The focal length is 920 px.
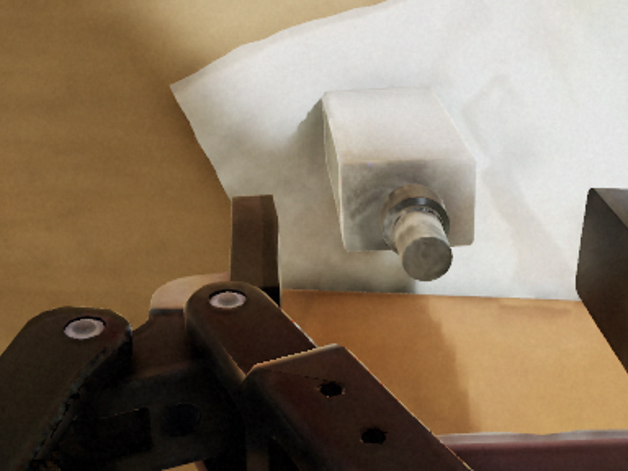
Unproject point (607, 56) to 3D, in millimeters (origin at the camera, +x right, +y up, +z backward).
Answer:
(79, 48, -250)

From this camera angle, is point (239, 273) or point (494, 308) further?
point (494, 308)

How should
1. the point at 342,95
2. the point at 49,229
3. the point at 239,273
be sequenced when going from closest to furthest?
the point at 239,273 < the point at 342,95 < the point at 49,229

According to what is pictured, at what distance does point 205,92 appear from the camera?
24.5 centimetres

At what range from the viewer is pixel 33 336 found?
4.45 inches

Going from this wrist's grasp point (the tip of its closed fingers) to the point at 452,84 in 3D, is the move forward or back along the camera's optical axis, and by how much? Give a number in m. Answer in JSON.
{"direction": "forward", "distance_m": 0.077}

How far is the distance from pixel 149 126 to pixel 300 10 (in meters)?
0.052

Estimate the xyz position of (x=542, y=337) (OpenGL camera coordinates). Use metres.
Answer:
(0.066, -0.030, -0.268)

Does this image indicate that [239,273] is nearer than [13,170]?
Yes

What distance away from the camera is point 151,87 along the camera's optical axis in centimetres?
24.7

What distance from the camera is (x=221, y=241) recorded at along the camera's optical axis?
0.269 m

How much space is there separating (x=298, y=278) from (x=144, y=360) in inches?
6.12

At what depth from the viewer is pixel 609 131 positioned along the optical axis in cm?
26.0

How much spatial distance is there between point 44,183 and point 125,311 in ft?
0.153

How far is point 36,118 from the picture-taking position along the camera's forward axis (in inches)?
9.79

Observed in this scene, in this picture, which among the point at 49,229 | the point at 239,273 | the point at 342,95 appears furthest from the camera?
the point at 49,229

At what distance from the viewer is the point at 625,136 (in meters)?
0.261

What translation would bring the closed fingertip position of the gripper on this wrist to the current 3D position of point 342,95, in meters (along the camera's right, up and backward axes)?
(-0.013, 0.037, -0.070)

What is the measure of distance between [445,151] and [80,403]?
121 millimetres

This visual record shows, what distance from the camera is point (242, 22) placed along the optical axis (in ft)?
0.791

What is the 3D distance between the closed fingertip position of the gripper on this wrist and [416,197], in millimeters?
21

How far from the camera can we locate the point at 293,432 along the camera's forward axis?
0.300 ft

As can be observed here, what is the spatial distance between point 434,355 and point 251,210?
0.118m

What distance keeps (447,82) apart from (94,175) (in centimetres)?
10.1

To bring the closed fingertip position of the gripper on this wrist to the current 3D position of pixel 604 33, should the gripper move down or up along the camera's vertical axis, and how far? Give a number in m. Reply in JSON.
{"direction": "up", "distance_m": 0.053}

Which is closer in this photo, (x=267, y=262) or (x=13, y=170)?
(x=267, y=262)

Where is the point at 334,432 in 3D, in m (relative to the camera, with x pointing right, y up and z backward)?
(0.002, -0.019, -0.089)
